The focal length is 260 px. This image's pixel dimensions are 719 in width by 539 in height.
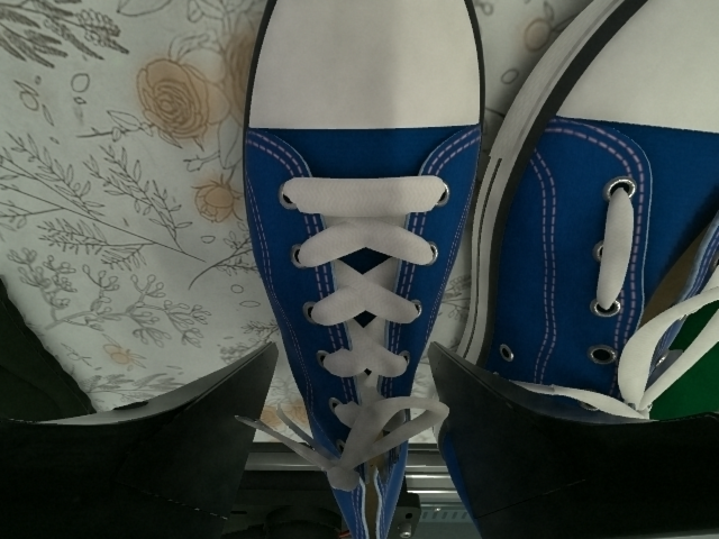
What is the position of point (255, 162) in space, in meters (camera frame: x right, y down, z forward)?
(-0.032, -0.033, 0.079)

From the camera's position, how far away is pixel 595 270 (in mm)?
83

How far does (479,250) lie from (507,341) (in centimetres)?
4.3

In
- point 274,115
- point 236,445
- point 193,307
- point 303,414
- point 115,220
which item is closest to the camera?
point 274,115

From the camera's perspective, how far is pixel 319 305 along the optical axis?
7.9 cm

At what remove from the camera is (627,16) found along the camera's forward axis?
6.8 cm

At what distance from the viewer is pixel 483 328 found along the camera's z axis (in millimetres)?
131

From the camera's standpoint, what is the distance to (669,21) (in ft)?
0.212

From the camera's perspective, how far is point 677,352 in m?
0.115

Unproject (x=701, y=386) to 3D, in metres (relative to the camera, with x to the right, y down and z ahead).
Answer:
(0.154, 0.053, 0.117)

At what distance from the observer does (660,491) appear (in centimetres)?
3.9

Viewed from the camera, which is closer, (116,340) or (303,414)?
(116,340)

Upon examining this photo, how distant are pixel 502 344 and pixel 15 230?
0.788ft

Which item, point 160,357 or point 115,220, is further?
point 160,357

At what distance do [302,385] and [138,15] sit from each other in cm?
14.8

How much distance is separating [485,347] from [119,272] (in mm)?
196

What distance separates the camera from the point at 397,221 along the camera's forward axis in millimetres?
77
